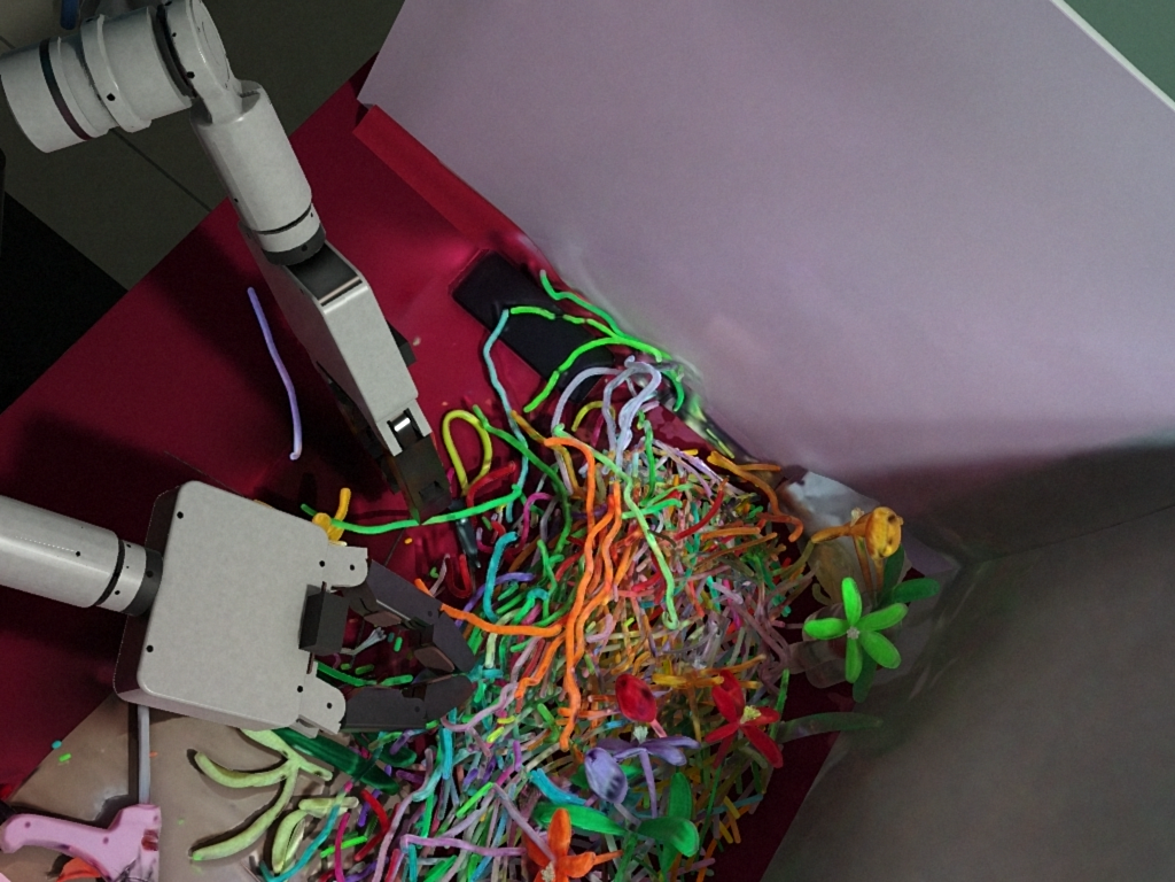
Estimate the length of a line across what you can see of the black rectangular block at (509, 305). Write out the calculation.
True size ≈ 13.2 cm
Opposite edges: (469, 270), (568, 357)
Size in pixels = √((568 − 469)² + (357 − 270)²) = 132 px
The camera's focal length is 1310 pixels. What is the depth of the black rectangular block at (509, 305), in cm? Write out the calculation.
Depth = focal length × true size / size in pixels = 1310 × 13.2 / 132 = 131.0 cm
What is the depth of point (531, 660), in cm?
111.3
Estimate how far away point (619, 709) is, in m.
1.161
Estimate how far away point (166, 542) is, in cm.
90.2
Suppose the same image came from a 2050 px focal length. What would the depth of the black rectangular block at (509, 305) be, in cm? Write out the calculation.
Depth = focal length × true size / size in pixels = 2050 × 13.2 / 132 = 205.0 cm
